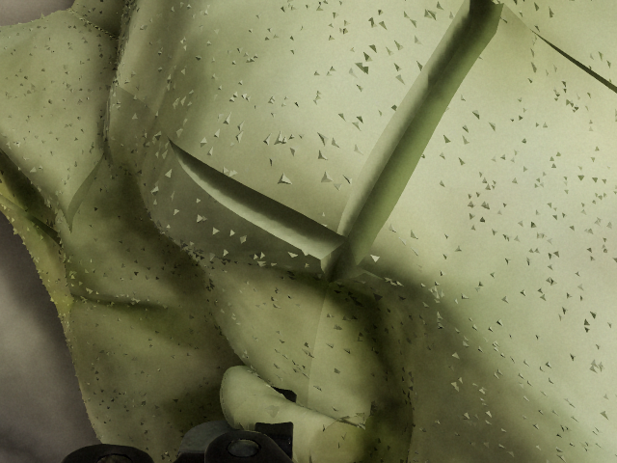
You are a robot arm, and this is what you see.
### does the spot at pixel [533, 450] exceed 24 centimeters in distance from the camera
no

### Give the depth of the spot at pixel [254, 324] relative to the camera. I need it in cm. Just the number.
14.3

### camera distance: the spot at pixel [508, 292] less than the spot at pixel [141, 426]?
yes

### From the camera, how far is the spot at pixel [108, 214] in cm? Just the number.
16.2

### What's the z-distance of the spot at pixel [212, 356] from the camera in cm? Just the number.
16.3

